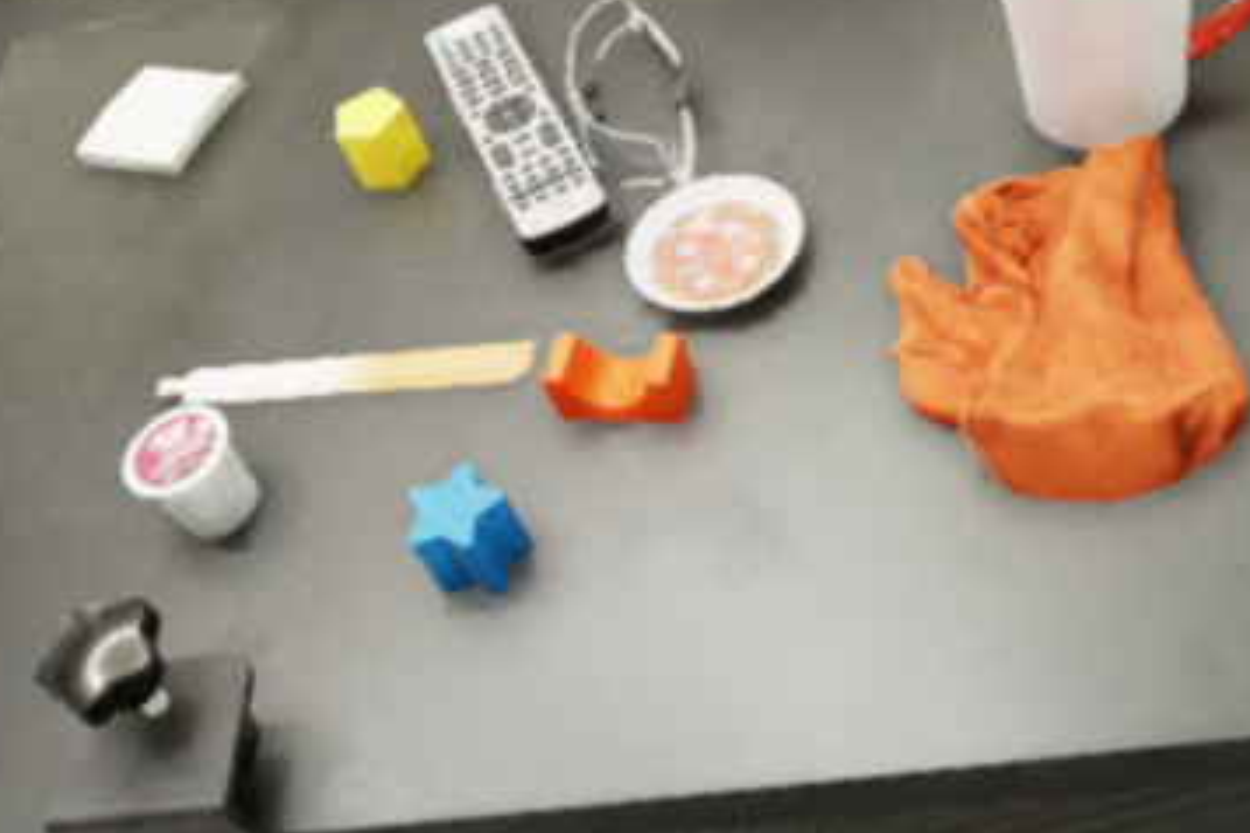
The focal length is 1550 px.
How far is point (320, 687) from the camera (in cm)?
64.9
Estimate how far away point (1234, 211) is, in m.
0.684
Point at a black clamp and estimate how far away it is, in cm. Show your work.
Pixel: (166, 785)
Opposite edges: (70, 727), (254, 718)
Apparent span = sqrt((254 - 70)^2 + (727 - 718)^2) = 184 px
Physical span ≈ 7.1 cm
Distance from the camera = focal length * physical span / apparent span = 1550 * 7.1 / 184 = 59.8 cm
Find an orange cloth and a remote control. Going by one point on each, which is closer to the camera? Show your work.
Orange cloth: at (1153, 393), depth ≈ 59.6 cm
Remote control: at (477, 78), depth ≈ 86.0 cm
Depths: 59.6 < 86.0
Answer: orange cloth
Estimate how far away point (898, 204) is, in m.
0.741
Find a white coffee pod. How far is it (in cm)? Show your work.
Pixel: (215, 495)
Opposite edges: (147, 424), (244, 521)
Apparent span = sqrt((244 - 147)^2 + (521 - 424)^2) = 137 px
Physical span ≈ 6.3 cm
Distance from the camera = focal length * physical span / apparent span = 1550 * 6.3 / 137 = 71.3 cm
